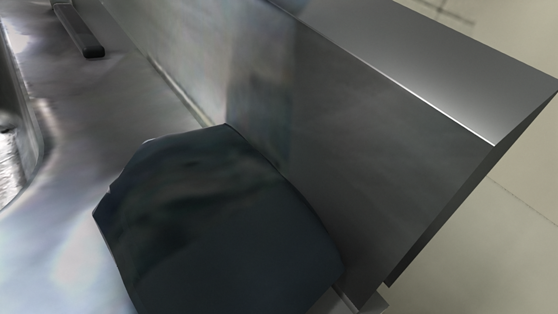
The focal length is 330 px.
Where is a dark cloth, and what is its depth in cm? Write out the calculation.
Position in the image: (172, 223)
Endpoints: (120, 275), (300, 192)
Size in the image = √((300 − 120)² + (275 − 192)²) = 198 px
Real size ≈ 10.2 cm
Depth = focal length × real size ÷ size in the image = 330 × 10.2 ÷ 198 = 17.0 cm
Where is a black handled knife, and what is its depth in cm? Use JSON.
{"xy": [82, 37], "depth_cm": 32.5}
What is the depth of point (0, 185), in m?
0.492
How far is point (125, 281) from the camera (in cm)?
14.2
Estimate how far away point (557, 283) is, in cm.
46.1
